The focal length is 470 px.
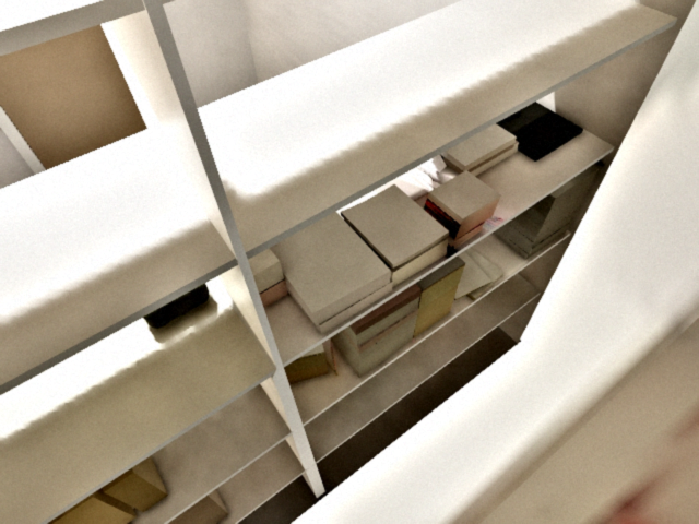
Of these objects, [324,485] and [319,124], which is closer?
[319,124]

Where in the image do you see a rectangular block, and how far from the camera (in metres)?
[410,264], 1.167 metres

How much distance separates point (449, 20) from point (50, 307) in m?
1.098

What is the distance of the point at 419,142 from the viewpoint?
91.1cm

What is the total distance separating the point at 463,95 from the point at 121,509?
1.276m

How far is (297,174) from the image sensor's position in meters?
0.867

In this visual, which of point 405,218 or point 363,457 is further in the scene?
point 363,457

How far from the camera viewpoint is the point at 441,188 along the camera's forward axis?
1260 millimetres

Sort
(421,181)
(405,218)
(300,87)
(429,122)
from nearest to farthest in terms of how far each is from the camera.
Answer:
(429,122)
(300,87)
(405,218)
(421,181)

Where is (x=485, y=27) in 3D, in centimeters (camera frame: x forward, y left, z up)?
(117.3, -33.7, 58.1)

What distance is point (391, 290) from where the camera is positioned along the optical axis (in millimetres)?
1188

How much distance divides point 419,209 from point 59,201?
0.809 metres

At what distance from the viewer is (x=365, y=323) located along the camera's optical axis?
123.5 centimetres

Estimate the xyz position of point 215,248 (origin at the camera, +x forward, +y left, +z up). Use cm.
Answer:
(76.5, 21.7, 2.2)

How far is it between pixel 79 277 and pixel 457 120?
29.10 inches

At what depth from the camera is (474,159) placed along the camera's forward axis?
4.448 ft

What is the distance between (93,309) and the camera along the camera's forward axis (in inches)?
27.60

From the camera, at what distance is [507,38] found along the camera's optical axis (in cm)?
113.7
